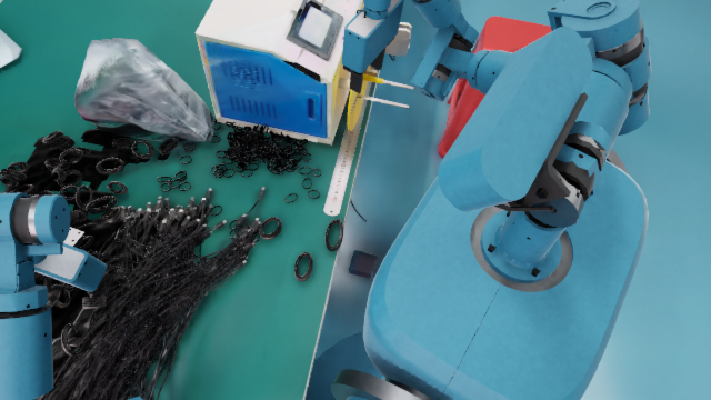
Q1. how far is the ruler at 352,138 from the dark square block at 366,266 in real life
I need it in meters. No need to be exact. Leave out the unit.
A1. 0.7

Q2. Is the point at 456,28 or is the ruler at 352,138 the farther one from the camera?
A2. ruler at 352,138

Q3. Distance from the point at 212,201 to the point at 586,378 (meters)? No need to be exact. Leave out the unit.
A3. 1.0

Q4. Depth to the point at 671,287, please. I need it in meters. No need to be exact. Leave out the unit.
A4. 2.0

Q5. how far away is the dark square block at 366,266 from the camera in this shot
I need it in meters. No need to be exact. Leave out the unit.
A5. 1.9

